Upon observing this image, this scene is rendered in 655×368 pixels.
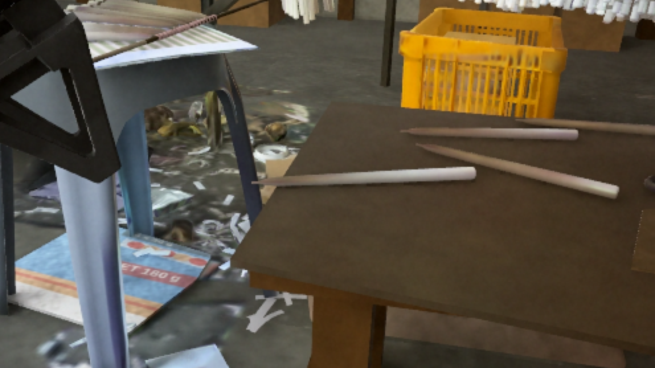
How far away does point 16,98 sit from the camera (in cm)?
65.9

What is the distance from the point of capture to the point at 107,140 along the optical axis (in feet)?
0.939

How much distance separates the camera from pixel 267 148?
1580mm

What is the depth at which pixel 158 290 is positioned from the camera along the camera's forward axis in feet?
3.142

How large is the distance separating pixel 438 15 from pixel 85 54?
140.1 cm

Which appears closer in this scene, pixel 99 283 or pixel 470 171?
pixel 470 171

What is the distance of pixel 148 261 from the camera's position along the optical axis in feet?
3.398

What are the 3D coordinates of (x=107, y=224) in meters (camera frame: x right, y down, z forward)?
(-0.260, 0.048, 0.710)

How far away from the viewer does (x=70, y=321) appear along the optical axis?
35.17 inches

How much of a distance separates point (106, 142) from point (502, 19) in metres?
1.461

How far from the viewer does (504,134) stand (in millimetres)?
665

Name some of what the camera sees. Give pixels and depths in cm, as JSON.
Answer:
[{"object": "yellow plastic crate", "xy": [537, 106], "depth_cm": 116.3}, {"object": "thin white stick", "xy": [458, 172], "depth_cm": 55.2}]

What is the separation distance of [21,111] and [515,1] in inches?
36.39

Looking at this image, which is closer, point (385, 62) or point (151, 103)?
point (151, 103)

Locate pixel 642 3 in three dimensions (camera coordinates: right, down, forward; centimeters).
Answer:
(49.1, -28.2, 93.7)

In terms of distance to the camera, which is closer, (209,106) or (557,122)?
(557,122)

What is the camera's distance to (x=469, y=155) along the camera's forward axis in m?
0.595

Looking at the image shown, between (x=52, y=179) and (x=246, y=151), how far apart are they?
2.279 ft
